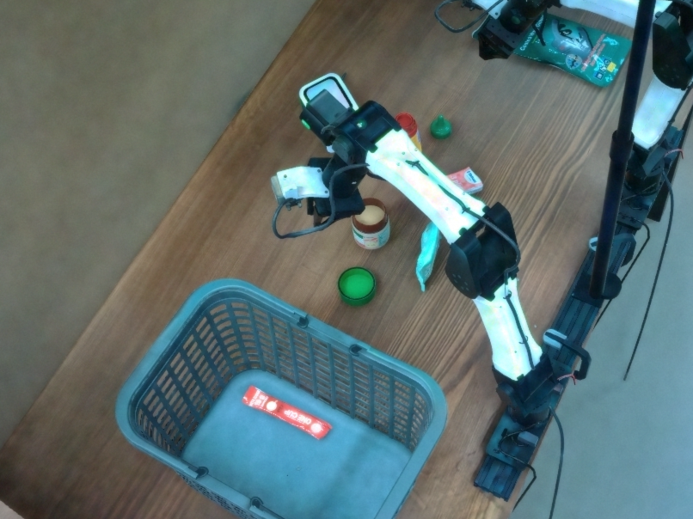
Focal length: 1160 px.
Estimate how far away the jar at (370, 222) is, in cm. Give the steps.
Actual size ≈ 9.5 cm
Edge pixels: (370, 197), (370, 248)
Size in pixels = 248 - 197 = 51 px
Distance from the camera = focal length * actual size / size in pixels = 1160 * 9.5 / 51 = 216.1 cm
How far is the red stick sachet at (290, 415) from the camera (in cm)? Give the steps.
Actual size ≈ 15.4 cm
Edge pixels: (245, 393), (326, 433)
Size in pixels = sqrt((326 - 245)^2 + (433 - 393)^2) = 90 px
Distance from the camera = focal length * actual size / size in pixels = 1160 * 15.4 / 90 = 198.5 cm
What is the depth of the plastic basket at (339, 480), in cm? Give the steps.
Actual size ≈ 44.2 cm
Edge pixels: (153, 342), (410, 491)
Size in pixels = sqrt((410 - 153)^2 + (491 - 342)^2) = 297 px
Distance from the camera = focal length * actual size / size in pixels = 1160 * 44.2 / 297 = 172.6 cm
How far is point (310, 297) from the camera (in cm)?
206.9
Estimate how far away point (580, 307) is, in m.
2.013
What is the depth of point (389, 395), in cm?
176.4
